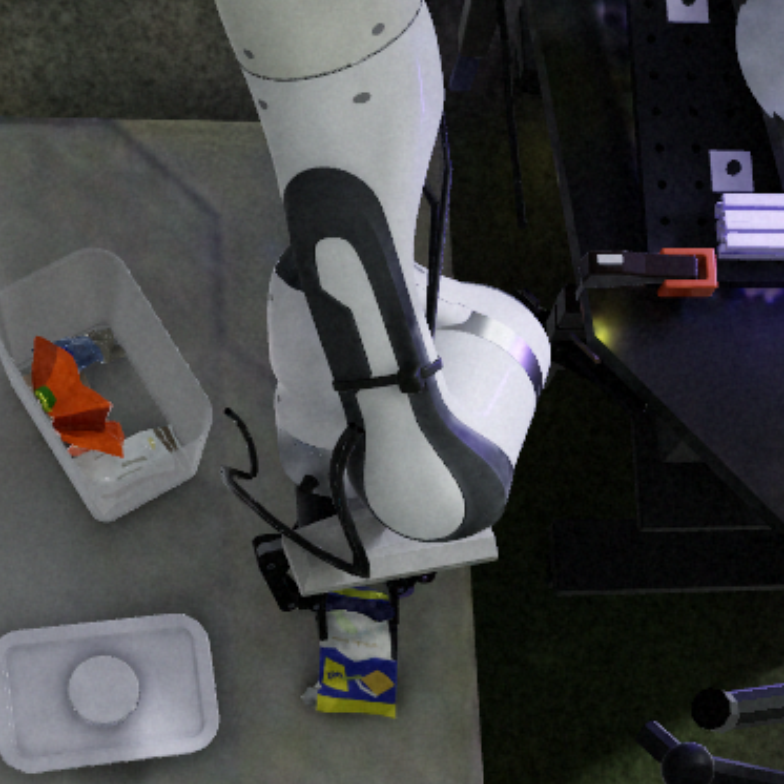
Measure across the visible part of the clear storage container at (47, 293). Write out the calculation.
Real span ≈ 18.8 cm
Opposite edges: (35, 271), (170, 489)
Apparent span = sqrt((170 - 35)^2 + (489 - 271)^2) = 256 px
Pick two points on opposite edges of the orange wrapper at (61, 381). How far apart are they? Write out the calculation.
Real span ≈ 9.7 cm
Opposite edges: (35, 338), (106, 453)
Apparent span = sqrt((106 - 35)^2 + (453 - 338)^2) = 135 px
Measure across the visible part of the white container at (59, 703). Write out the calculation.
Real span ≈ 10.4 cm
Opposite edges: (94, 622), (111, 762)
Apparent span = sqrt((111 - 94)^2 + (762 - 622)^2) = 141 px
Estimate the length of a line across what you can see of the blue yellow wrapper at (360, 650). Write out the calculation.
Real span ≈ 5.8 cm
Opposite edges: (319, 647), (397, 654)
Apparent span = sqrt((397 - 319)^2 + (654 - 647)^2) = 78 px
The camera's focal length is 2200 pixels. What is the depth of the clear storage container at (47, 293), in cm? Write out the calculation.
Distance from the camera = focal length * real span / apparent span = 2200 * 18.8 / 256 = 161.6 cm
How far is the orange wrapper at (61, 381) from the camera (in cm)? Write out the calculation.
Distance from the camera = focal length * real span / apparent span = 2200 * 9.7 / 135 = 158.1 cm
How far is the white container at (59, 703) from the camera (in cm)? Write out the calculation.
Distance from the camera = focal length * real span / apparent span = 2200 * 10.4 / 141 = 162.3 cm
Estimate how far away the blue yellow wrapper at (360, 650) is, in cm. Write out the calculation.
Distance from the camera = focal length * real span / apparent span = 2200 * 5.8 / 78 = 163.6 cm
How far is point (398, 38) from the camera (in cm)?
120.7
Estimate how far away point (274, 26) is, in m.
1.18
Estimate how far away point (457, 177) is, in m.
2.23
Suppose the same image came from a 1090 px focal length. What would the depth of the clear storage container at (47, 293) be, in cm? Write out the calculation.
Distance from the camera = focal length * real span / apparent span = 1090 * 18.8 / 256 = 80.0 cm
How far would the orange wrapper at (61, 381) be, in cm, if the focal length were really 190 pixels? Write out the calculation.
Distance from the camera = focal length * real span / apparent span = 190 * 9.7 / 135 = 13.7 cm
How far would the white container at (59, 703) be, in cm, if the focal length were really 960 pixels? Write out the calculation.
Distance from the camera = focal length * real span / apparent span = 960 * 10.4 / 141 = 70.8 cm
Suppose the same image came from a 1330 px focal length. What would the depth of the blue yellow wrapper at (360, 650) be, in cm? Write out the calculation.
Distance from the camera = focal length * real span / apparent span = 1330 * 5.8 / 78 = 98.9 cm
